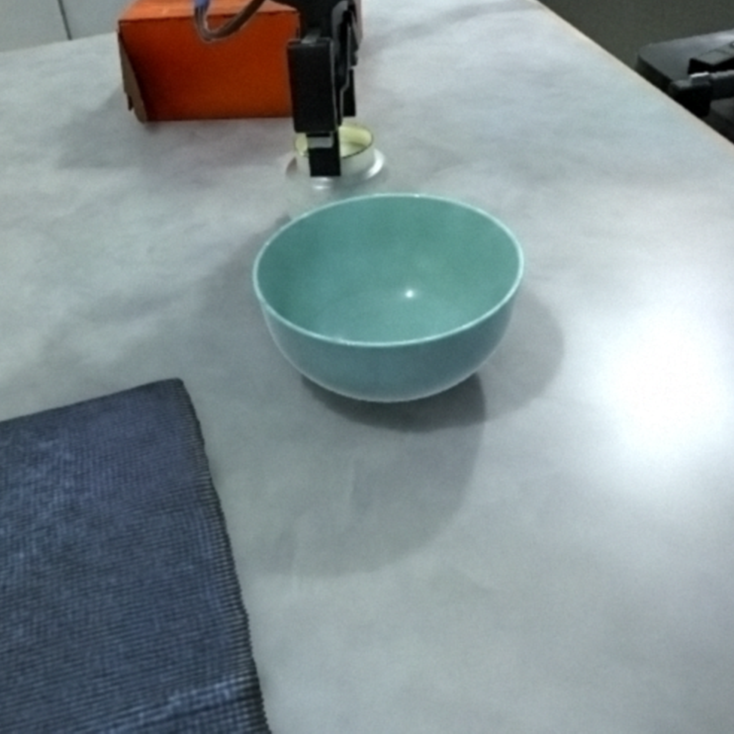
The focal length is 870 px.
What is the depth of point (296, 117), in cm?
55.9
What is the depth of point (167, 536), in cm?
44.2
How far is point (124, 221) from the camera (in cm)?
71.2
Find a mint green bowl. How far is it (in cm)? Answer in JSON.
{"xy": [391, 258], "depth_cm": 56.2}
